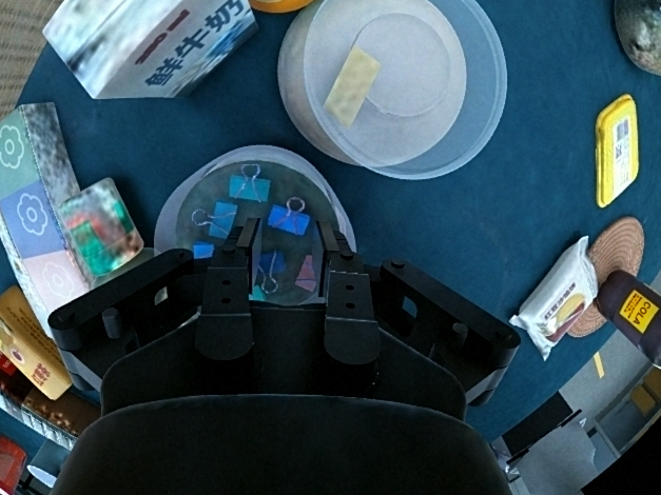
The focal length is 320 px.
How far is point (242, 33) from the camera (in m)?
0.16
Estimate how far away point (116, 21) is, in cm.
8.4
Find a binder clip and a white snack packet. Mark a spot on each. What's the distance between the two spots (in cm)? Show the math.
Binder clip: at (278, 217), depth ≈ 16.0 cm
White snack packet: at (570, 277), depth ≈ 20.5 cm
Difference across the image ≈ 26.3 cm
Depth difference = 20.5 − 16.0 = 4.5 cm
Straight-line distance = √(difference across the image² + depth difference²) = √(26.3² + 4.5²) = 26.7 cm
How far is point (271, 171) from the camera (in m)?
0.16
